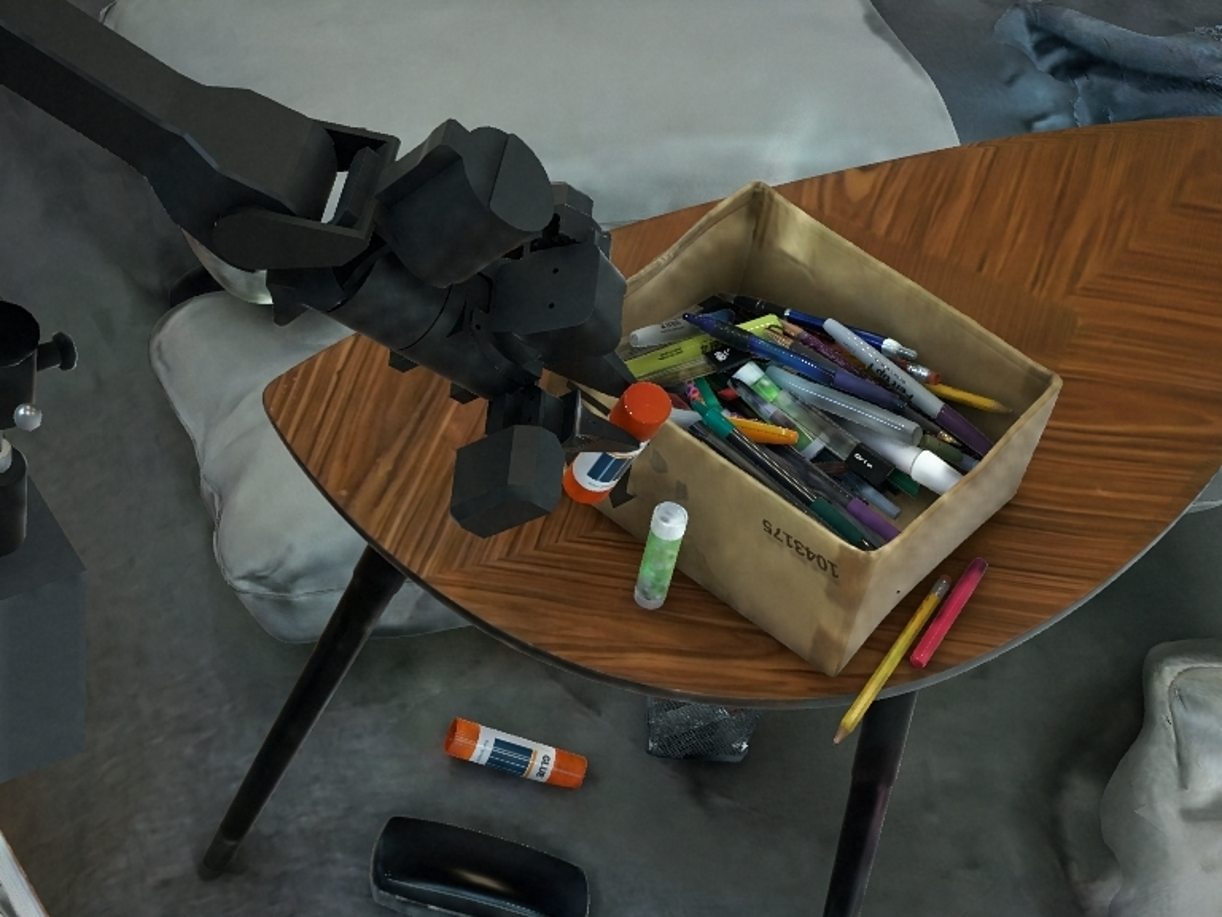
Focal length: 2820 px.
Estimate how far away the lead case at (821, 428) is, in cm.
168.6
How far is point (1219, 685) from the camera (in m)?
2.16
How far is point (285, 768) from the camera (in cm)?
196.3
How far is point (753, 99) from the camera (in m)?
2.31
